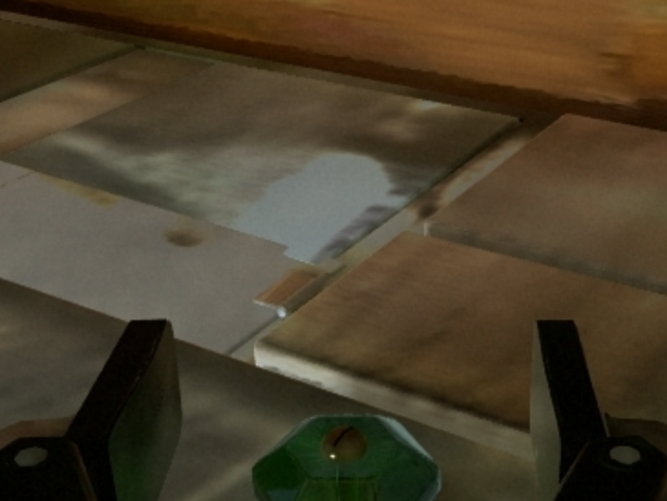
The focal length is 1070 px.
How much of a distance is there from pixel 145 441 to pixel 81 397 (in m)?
0.082

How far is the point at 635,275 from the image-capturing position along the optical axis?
2.019 feet

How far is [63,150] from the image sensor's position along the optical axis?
85.8 cm

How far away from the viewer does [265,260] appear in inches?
26.81

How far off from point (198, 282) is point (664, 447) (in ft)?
1.749

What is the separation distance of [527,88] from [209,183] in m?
0.352

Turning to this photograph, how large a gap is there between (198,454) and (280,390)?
2.6 cm

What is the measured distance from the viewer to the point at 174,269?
26.54 inches

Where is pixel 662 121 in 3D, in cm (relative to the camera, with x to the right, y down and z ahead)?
(29.0, -11.4, 92.8)

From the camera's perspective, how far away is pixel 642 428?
0.476 feet

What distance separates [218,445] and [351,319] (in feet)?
1.164

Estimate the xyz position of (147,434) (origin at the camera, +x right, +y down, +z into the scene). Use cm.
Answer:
(-2.7, 2.7, 16.1)

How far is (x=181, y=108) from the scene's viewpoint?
3.058ft

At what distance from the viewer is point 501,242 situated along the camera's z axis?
66.0 centimetres

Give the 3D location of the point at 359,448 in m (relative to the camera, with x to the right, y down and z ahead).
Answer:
(0.004, 0.033, 0.179)

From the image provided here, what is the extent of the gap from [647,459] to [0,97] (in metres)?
0.928

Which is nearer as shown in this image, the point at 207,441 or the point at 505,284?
the point at 207,441

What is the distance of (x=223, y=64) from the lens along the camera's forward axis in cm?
103.5

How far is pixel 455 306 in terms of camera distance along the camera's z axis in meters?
0.580
